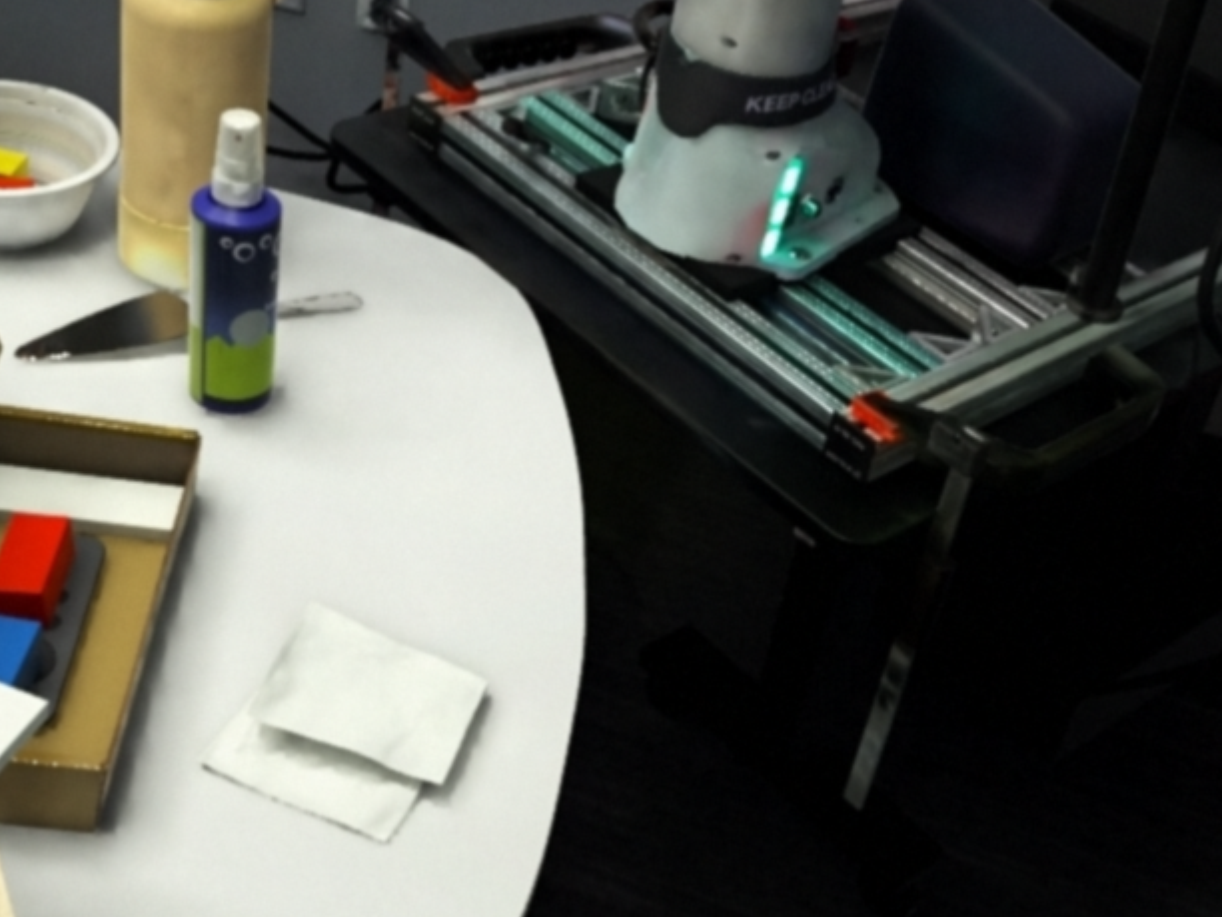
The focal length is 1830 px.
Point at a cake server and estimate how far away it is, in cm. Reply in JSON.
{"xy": [128, 314], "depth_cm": 116.2}
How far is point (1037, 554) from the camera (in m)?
2.123
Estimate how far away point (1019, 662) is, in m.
1.968
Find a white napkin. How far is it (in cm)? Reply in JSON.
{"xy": [338, 758], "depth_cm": 91.9}
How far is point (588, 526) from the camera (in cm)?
232.6
